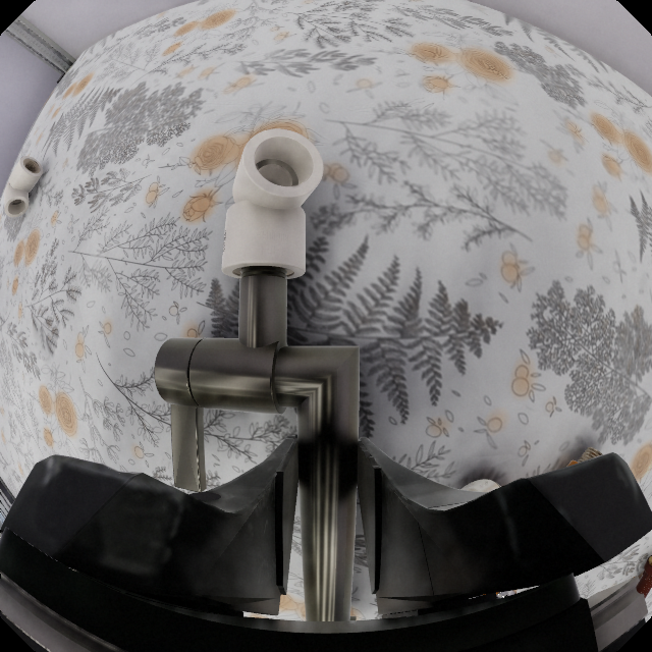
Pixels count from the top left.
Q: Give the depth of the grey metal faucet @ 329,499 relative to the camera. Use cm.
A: 11.1cm.
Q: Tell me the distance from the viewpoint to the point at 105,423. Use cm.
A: 17.4cm.
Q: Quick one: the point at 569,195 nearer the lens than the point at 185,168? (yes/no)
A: Yes.
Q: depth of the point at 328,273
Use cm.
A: 15.1cm.
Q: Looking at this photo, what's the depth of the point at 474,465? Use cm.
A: 13.6cm.
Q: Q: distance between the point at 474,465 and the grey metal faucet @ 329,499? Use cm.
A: 8.2cm.
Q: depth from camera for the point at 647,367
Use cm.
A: 11.7cm.
